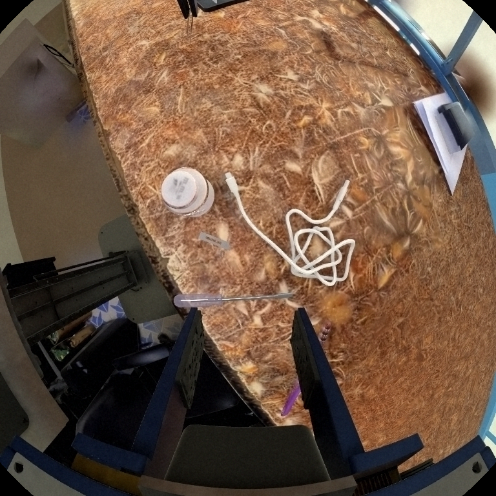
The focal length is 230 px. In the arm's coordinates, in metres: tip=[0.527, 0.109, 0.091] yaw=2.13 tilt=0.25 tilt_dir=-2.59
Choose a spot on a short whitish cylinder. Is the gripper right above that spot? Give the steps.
Short whitish cylinder: at (182, 190)
Going straight down, the gripper lands at: (247, 273)
Gap right in the image ≈ -0.065 m
Gap up in the image ≈ 0.096 m
Image right, in the arm's axes = (cos(yaw), sin(yaw)) = (cos(2.13), sin(2.13)) = (-0.531, 0.848)
Image up, in the arm's axes = (-sin(yaw), cos(yaw)) = (-0.848, -0.531)
Move = gap right × image right + gap up × image up = -0.065 × (-0.531, 0.848) + 0.096 × (-0.848, -0.531) = (-0.047, -0.106) m
Target = tip + move = (0.527, 0.109) + (-0.047, -0.106) = (0.480, 0.003) m
Distance to move = √((-0.047)² + (-0.106)²) = 0.116 m
Lined up (within 0.02 m)? 0.116 ≥ 0.02, so no
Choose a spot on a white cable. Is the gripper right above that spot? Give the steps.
White cable: at (232, 187)
Going straight down, the gripper lands at: (247, 273)
Gap right in the image ≈ -0.017 m
Gap up in the image ≈ 0.104 m
Image right, in the arm's axes = (cos(yaw), sin(yaw)) = (cos(2.13), sin(2.13)) = (-0.531, 0.848)
Image up, in the arm's axes = (-sin(yaw), cos(yaw)) = (-0.848, -0.531)
Move = gap right × image right + gap up × image up = -0.017 × (-0.531, 0.848) + 0.104 × (-0.848, -0.531) = (-0.079, -0.070) m
Target = tip + move = (0.527, 0.109) + (-0.079, -0.070) = (0.448, 0.039) m
Distance to move = √((-0.079)² + (-0.070)²) = 0.106 m
Lined up (within 0.02 m)? 0.106 ≥ 0.02, so no
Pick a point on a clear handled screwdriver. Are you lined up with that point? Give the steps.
Clear handled screwdriver: at (195, 301)
Going straight down, the gripper lands at: (247, 273)
Gap right in the image ≈ -0.065 m
Gap up in the image ≈ -0.032 m
Image right, in the arm's axes = (cos(yaw), sin(yaw)) = (cos(2.13), sin(2.13)) = (-0.531, 0.848)
Image up, in the arm's axes = (-sin(yaw), cos(yaw)) = (-0.848, -0.531)
Move = gap right × image right + gap up × image up = -0.065 × (-0.531, 0.848) + (-0.032) × (-0.848, -0.531) = (0.062, -0.038) m
Target = tip + move = (0.527, 0.109) + (0.062, -0.038) = (0.589, 0.071) m
Distance to move = √(0.062² + (-0.038)²) = 0.073 m
Lined up (within 0.02 m)? 0.073 ≥ 0.02, so no
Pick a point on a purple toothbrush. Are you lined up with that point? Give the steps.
Purple toothbrush: at (292, 397)
Going straight down, the gripper lands at: (247, 273)
Gap right in the image ≈ 0.068 m
Gap up in the image ≈ -0.196 m
Image right, in the arm's axes = (cos(yaw), sin(yaw)) = (cos(2.13), sin(2.13)) = (-0.531, 0.848)
Image up, in the arm's axes = (-sin(yaw), cos(yaw)) = (-0.848, -0.531)
Move = gap right × image right + gap up × image up = 0.068 × (-0.531, 0.848) + (-0.196) × (-0.848, -0.531) = (0.130, 0.162) m
Target = tip + move = (0.527, 0.109) + (0.130, 0.162) = (0.657, 0.271) m
Distance to move = √(0.130² + 0.162²) = 0.208 m
Lined up (within 0.02 m)? 0.208 ≥ 0.02, so no
